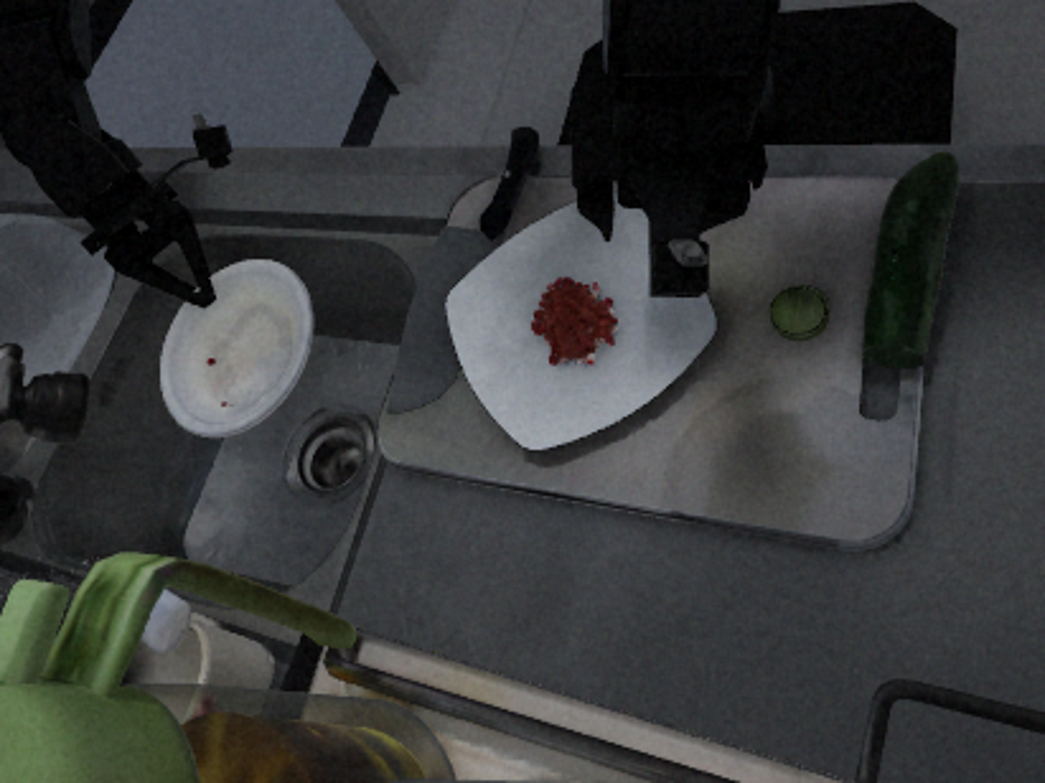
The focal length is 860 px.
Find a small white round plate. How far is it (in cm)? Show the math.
Location: (278, 331)
Opposite edges: (170, 415), (302, 283)
Apparent size = √((302 - 170)² + (415 - 283)²) = 187 px
True size ≈ 15.0 cm
Distance = focal length × true size / apparent size = 860 × 15.0 / 187 = 69.0 cm
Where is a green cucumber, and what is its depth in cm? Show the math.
Location: (929, 191)
Opposite edges: (888, 368), (928, 155)
Apparent size = √((928 - 888)² + (368 - 155)²) = 217 px
True size ≈ 15.0 cm
Distance = focal length × true size / apparent size = 860 × 15.0 / 217 = 59.4 cm
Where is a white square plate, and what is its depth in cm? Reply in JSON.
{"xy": [540, 252], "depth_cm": 69.3}
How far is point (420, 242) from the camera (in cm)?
78.9
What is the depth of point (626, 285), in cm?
65.3
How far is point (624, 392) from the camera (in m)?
0.606
